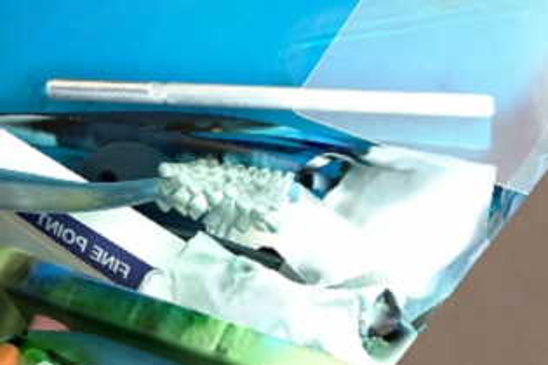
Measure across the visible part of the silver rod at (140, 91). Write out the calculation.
Physical size: about 6.3 cm
Edges: (47, 88), (293, 98)
Size in pixels = sqrt((293 - 47)^2 + (98 - 88)^2) = 246 px
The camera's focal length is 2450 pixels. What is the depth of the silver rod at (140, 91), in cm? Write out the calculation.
Distance = focal length * physical size / size in pixels = 2450 * 6.3 / 246 = 62.7 cm
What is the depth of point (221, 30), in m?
0.643
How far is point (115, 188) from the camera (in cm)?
58.2
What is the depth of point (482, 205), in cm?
61.4
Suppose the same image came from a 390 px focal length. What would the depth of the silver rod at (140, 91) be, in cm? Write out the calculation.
Distance = focal length * physical size / size in pixels = 390 * 6.3 / 246 = 10.0 cm
